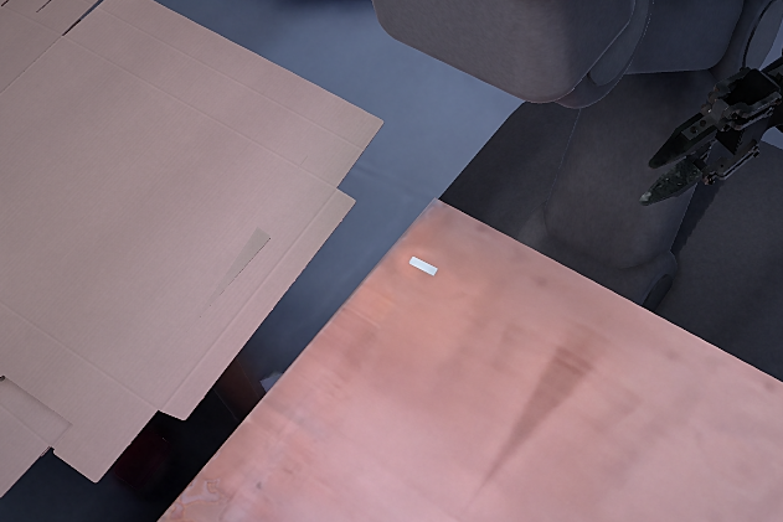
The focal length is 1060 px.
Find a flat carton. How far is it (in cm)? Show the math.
Location: (148, 141)
Opposite edges: (13, 382), (199, 25)
Size in the image = √((199 - 13)² + (382 - 25)²) = 403 px
True size ≈ 39.9 cm
Distance from the camera = focal length · true size / size in the image = 1060 · 39.9 / 403 = 104.9 cm
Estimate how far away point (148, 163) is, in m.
1.015
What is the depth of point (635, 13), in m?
0.929
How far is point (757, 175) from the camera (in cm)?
152.3
